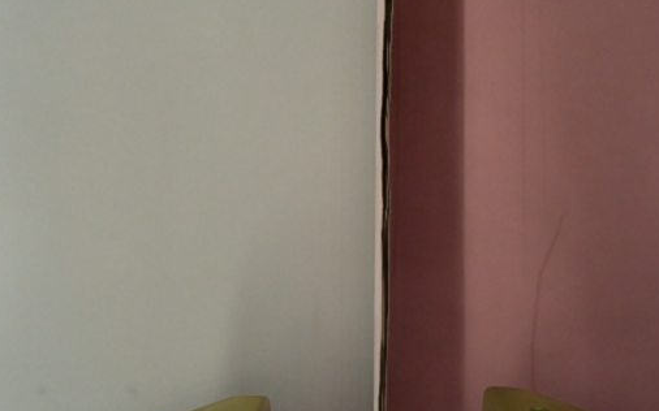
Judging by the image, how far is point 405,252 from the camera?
0.402ft

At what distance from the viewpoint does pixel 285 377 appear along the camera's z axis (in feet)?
0.397

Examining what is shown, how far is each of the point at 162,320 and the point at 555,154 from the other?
2.87 inches

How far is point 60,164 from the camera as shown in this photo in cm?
11.9

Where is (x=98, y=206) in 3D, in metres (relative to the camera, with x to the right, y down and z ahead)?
(-0.038, 0.000, 0.119)

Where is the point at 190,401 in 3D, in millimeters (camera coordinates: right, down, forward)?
(-22, 32, 119)

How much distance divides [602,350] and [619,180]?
3.0 centimetres

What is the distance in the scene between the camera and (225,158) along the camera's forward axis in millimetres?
122

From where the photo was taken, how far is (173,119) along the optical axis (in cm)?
12.1

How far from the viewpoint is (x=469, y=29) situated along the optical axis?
127mm

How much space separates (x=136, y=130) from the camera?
120 mm

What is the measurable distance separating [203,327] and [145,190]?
2.5 centimetres

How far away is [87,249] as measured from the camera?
11.8cm

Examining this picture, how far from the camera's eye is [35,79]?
119 mm

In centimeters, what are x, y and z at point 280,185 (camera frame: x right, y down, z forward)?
(-0.8, -0.3, 12.3)

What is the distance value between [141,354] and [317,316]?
0.029 meters

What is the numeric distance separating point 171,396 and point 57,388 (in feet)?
0.059
